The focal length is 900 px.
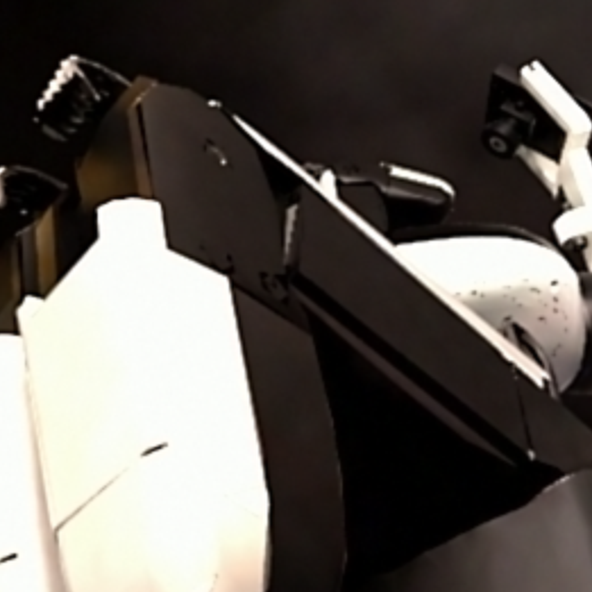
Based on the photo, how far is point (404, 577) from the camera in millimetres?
84

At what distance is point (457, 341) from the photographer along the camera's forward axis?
0.092 metres

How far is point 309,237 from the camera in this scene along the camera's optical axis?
3.23 inches

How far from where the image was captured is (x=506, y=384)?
0.095 m

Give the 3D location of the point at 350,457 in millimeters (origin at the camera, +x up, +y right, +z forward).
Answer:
(-15, 5, 84)

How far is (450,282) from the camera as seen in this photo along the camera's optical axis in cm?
32.2

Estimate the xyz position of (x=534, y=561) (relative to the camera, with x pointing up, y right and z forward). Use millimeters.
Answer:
(-23, 20, 75)

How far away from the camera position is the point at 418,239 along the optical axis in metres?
0.334

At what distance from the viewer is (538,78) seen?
408mm

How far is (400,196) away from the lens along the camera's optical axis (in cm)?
36.7

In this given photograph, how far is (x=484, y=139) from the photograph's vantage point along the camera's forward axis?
430 mm

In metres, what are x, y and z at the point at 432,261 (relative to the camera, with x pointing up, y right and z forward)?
(0.011, 0.047, 0.324)
